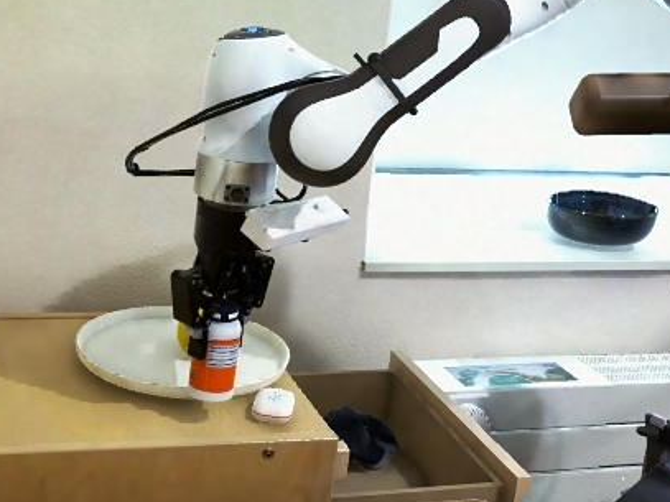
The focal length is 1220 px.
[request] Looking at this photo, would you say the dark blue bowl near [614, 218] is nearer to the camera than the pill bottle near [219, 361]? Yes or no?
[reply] No.
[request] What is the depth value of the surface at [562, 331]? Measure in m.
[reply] 2.03 meters.
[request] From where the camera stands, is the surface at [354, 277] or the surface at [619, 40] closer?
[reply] The surface at [354, 277].
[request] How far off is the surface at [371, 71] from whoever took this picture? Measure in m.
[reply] 1.13 meters.
